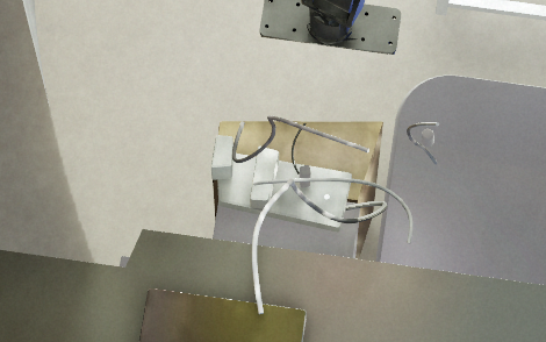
1. Need depth of point 234,232 from the camera.
4.13 metres
2. What's the camera depth reading for point 302,18?
3.93 metres
3. Please verify whether the lens is less than 8 metres from point 350,193. Answer yes or no.
Yes
